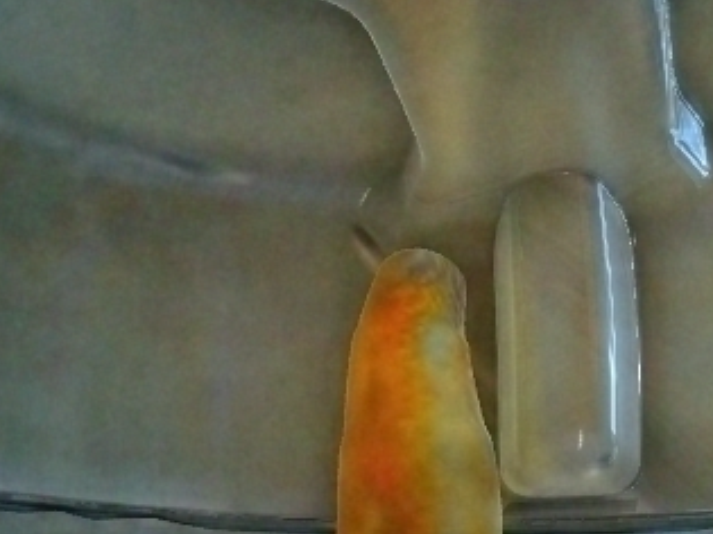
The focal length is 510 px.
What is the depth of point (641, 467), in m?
0.103
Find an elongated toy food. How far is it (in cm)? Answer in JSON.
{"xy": [404, 462], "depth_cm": 8.6}
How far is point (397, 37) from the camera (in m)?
0.064
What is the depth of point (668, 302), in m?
0.108
